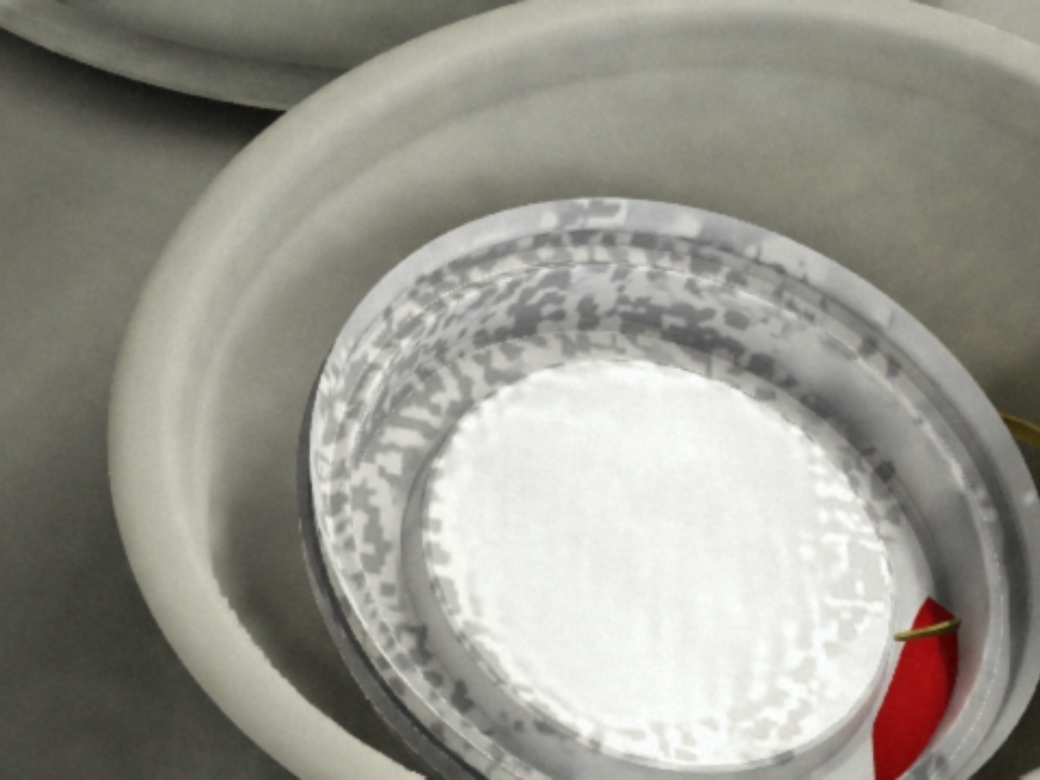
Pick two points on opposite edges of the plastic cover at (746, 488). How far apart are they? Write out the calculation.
Actual span ≈ 9.6 cm
Opposite edges: (312, 488), (1035, 488)
Apparent span = 1035 − 312 = 723 px
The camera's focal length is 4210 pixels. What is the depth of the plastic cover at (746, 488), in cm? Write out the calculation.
Distance = focal length × actual span / apparent span = 4210 × 9.6 / 723 = 55.9 cm
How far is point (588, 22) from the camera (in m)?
0.576
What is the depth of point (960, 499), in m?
0.549
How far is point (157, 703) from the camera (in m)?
0.567
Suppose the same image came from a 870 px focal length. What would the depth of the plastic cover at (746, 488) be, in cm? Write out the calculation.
Distance = focal length × actual span / apparent span = 870 × 9.6 / 723 = 11.6 cm
